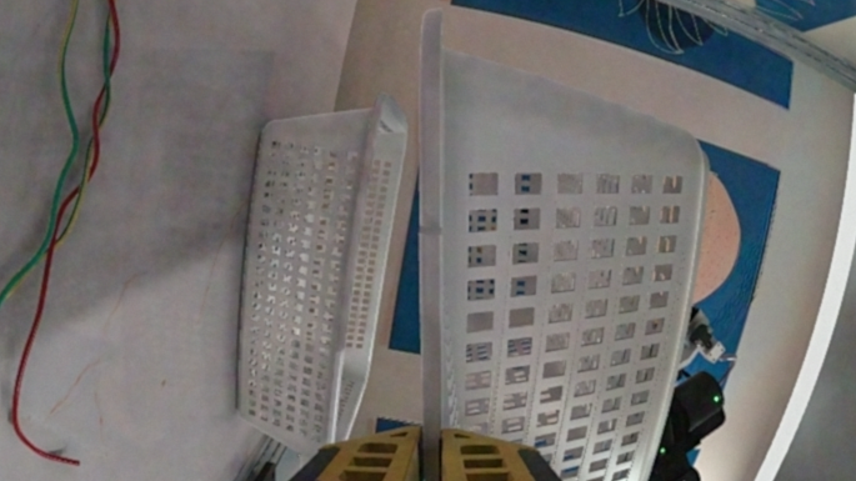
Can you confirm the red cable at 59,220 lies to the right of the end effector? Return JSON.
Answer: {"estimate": false}
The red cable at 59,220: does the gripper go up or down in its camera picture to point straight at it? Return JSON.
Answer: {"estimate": "up"}
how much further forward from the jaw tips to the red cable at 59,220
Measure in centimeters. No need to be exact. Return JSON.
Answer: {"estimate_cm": 1}
